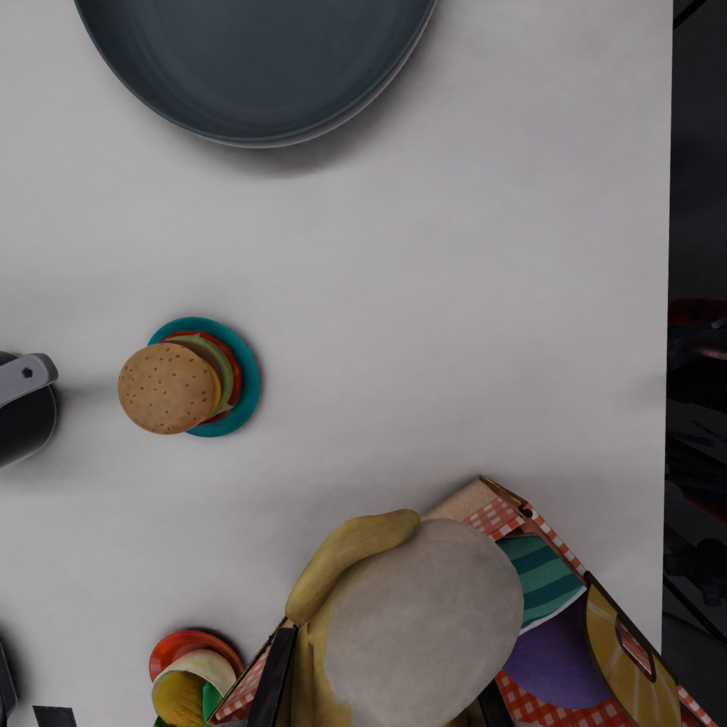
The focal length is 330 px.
Q1. How much more distant than the banana plush toy at (397,616) is the spot at (554,631)?
A: 10.6 cm B: 7.0 cm
A1. A: 10.6 cm

Q2. I'd like the distance from the camera to the toy burger at (162,384).
A: 10.3 cm B: 2.2 cm C: 22.3 cm D: 4.8 cm
A2. C: 22.3 cm

Q3. Tell me the distance between the spot at (121,541) and the toy burger at (162,384).
A: 13.2 cm B: 22.0 cm C: 36.6 cm D: 7.9 cm
A3. B: 22.0 cm

